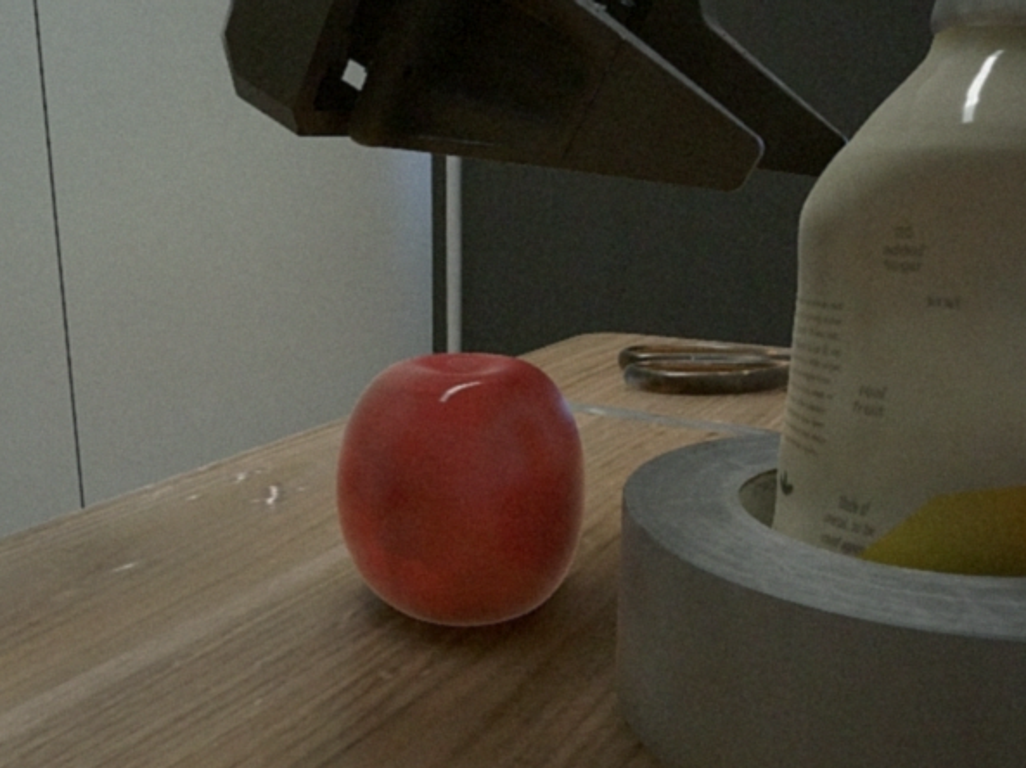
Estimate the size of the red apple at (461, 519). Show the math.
Real size ≈ 7.8 cm
Edges: (461, 352), (461, 625)
Size in pixels = 625 - 352 = 273 px
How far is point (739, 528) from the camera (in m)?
0.230
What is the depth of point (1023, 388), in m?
0.204
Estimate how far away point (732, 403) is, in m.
0.546
